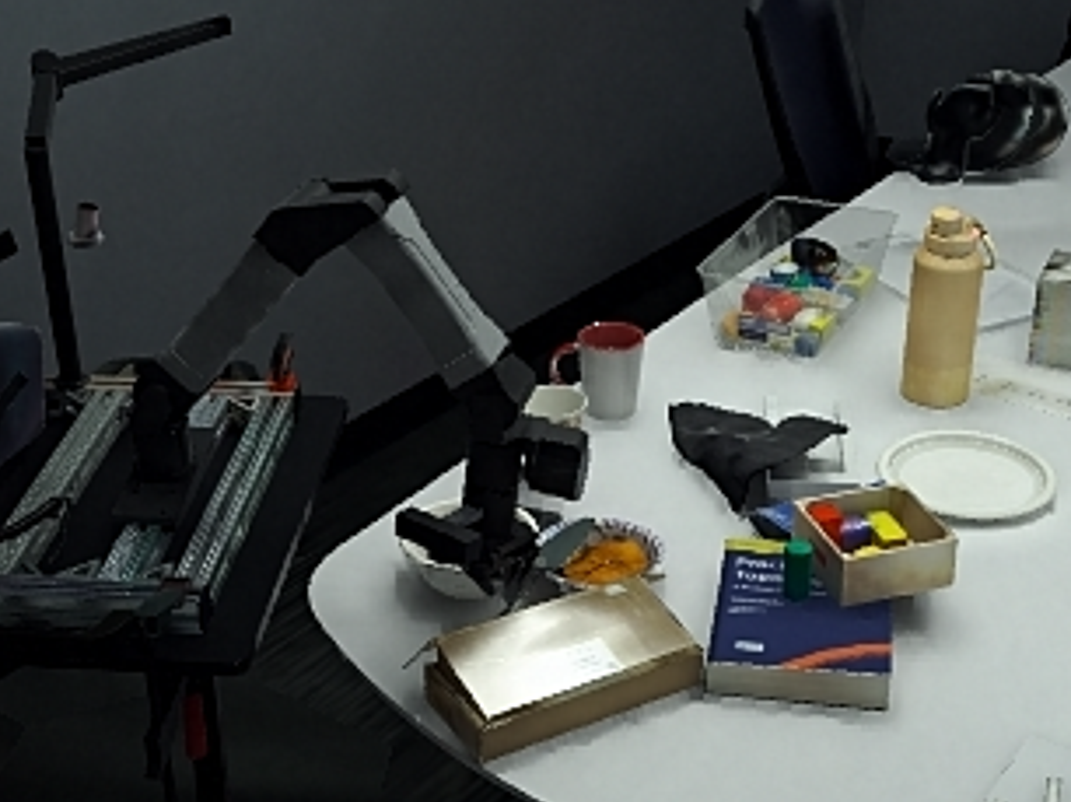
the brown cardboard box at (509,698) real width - 0.13 metres
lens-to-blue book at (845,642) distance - 1.85 metres
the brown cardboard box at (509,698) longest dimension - 0.27 metres
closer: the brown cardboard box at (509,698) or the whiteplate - the brown cardboard box
